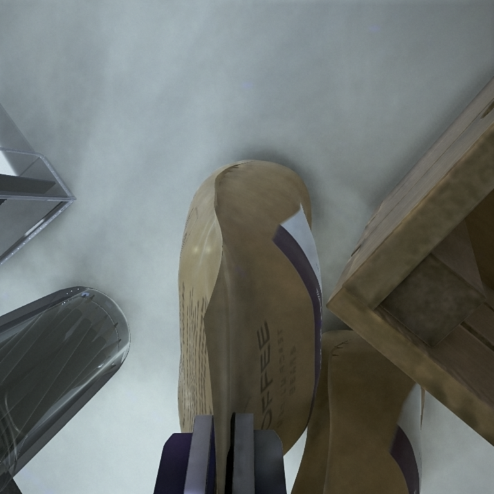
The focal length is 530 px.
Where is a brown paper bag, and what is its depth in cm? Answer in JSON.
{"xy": [242, 301], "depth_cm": 15.2}
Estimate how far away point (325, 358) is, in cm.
25.9
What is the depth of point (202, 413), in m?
0.16
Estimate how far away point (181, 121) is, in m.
0.30
